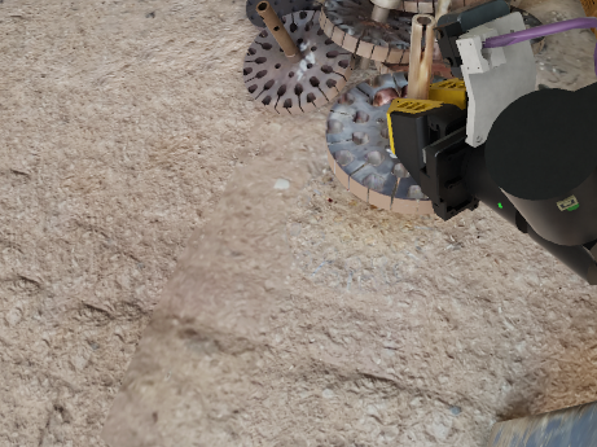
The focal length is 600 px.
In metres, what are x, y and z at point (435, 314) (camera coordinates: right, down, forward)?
(0.125, 0.084, 0.534)

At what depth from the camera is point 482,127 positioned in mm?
336

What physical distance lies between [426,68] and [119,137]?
44.3 centimetres

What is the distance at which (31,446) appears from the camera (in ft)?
1.730

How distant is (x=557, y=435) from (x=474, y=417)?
0.199 meters

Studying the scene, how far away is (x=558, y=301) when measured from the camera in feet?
1.699

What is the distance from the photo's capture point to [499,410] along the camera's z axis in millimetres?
478

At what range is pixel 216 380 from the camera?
0.536m

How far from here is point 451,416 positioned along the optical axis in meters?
0.484

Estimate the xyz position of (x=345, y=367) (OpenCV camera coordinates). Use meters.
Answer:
(0.040, 0.129, 0.523)

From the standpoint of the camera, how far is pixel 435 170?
0.343m

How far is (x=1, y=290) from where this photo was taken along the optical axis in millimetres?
624
